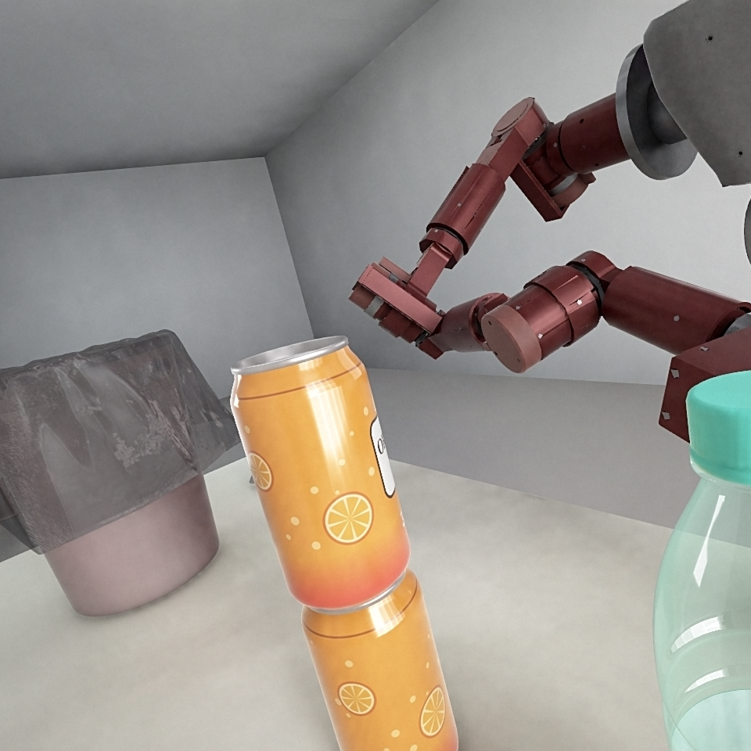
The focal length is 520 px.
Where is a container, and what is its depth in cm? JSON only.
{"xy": [64, 455], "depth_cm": 45.3}
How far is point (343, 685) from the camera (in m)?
0.246
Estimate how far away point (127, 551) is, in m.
0.499
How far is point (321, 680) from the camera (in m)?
0.258
